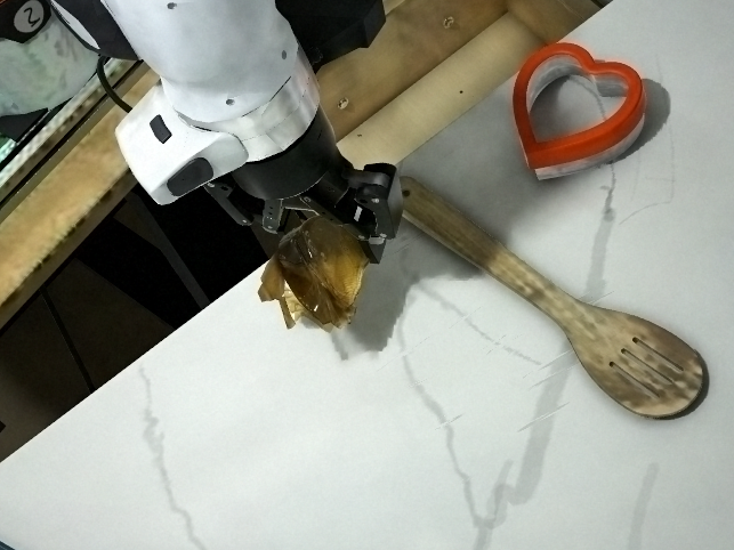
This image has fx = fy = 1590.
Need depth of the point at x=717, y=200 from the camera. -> Along the camera's viewing axis, the point at x=717, y=200 is 1157 mm out.
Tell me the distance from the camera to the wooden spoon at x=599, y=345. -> Relative to the camera, the wooden spoon at x=599, y=345 sits at a depth of 1116 mm.
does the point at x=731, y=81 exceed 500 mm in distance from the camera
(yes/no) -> yes
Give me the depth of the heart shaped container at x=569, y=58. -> In camera coordinates, the heart shaped container at x=569, y=58 has a depth of 1228 mm.
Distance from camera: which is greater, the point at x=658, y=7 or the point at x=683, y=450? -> Comparing the point at x=683, y=450 and the point at x=658, y=7, the more distant object is the point at x=658, y=7.
